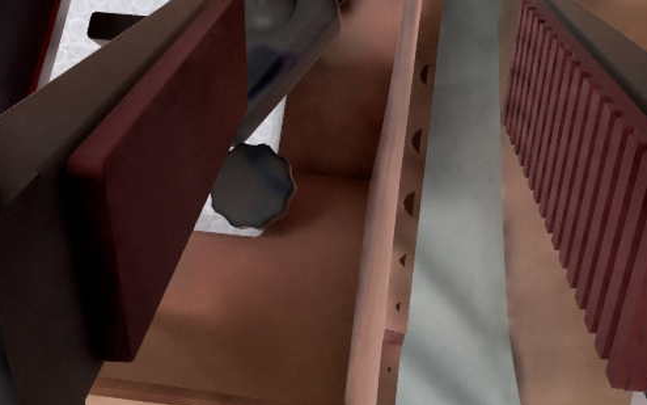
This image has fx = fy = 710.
Operator: Guess how far point <538, 17> is from the lens. [inches] No need to be exact. Reply in plain English.
Robot: Somewhere near 4 inches.
Operator: nearer the camera? point <170, 127> or point <489, 164>
Reply in plain English.
Robot: point <170, 127>
Operator: Determine whether point <261, 299> is positioned at a distance of less than 3.5 inches from the camera. Return a boolean.
Robot: false
Operator: what's the real distance point <486, 163> to point <538, 17>
[inches] No need to be exact. Reply in plain English.
Robot: Estimated: 7 inches.
Operator: From where the camera is, is point <486, 163> the more distant one compared to point <552, 201>? Return a boolean.
Robot: true
Operator: If I'm looking through this camera, how far away is point <582, 70> in inches? No need to be exact. Reply in plain English.
Robot: About 3 inches from the camera.
Operator: So how far is point <170, 127> from point <552, 201> in inches? No need to be exact. Reply in plain English.
Robot: I'd say 2 inches.
